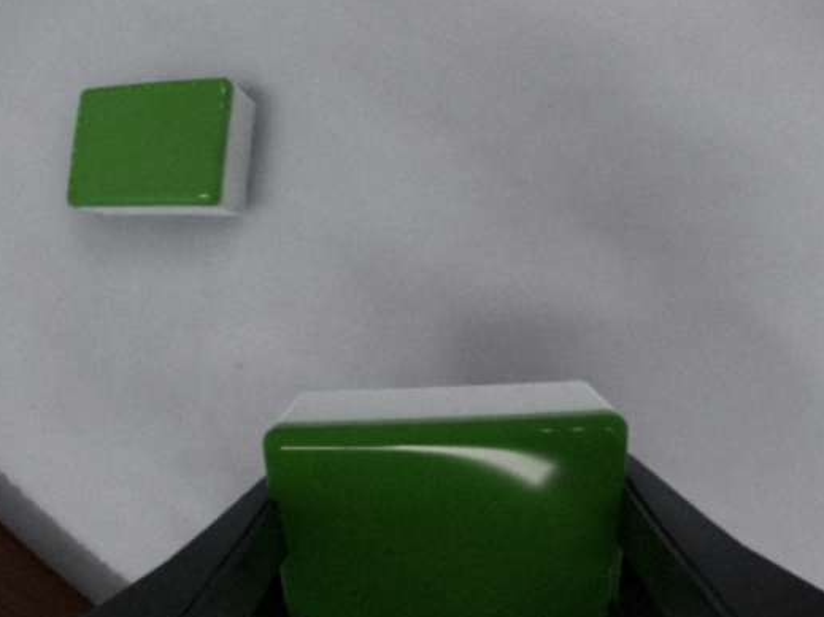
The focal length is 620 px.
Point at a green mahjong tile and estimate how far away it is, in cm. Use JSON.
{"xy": [524, 543], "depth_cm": 8.5}
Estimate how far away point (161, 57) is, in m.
0.178
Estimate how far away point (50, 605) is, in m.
0.178
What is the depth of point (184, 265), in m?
0.184
